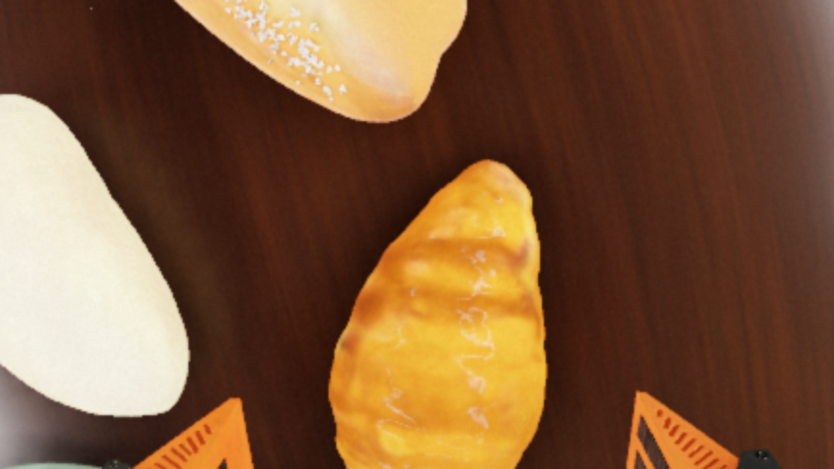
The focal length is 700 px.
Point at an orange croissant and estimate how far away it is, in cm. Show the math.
Position in the image: (471, 370)
Endpoints: (352, 312), (540, 415)
Size in pixels = sqrt((540 - 352)**2 + (415 - 312)**2) = 214 px
True size ~ 6.7 cm
Depth = focal length * true size / size in pixels = 700 * 6.7 / 214 = 21.9 cm
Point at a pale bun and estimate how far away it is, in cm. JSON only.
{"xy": [29, 189], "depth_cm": 18.8}
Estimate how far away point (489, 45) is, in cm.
22.5
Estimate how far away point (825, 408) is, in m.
0.252
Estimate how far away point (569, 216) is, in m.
0.238
